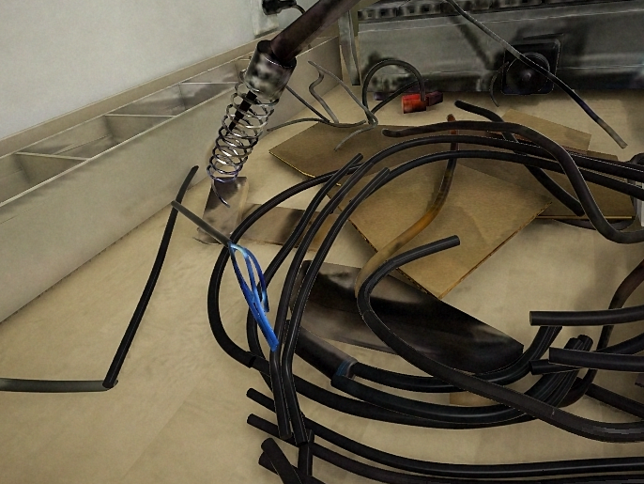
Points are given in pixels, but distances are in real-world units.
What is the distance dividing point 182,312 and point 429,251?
0.160 m

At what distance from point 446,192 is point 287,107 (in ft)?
1.127

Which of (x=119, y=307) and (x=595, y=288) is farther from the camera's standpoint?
(x=119, y=307)

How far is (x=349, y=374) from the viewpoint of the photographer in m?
0.198

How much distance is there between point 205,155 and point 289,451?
13.07 inches

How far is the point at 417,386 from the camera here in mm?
188

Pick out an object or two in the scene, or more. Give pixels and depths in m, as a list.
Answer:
- small red block (408, 101): 0.537 m

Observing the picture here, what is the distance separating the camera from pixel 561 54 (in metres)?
0.488

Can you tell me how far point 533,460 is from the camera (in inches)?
7.07

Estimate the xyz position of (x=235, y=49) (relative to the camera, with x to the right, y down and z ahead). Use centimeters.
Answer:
(-13.6, -30.0, 68.2)

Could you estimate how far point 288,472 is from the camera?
7.01 inches

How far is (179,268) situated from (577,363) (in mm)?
258

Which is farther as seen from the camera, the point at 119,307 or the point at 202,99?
the point at 202,99

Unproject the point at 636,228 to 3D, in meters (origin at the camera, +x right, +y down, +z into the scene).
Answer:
(0.208, -0.009, 0.297)

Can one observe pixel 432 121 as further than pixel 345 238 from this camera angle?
Yes

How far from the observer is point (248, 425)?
20.9cm

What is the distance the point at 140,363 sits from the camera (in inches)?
9.86

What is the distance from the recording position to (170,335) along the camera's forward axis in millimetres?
267
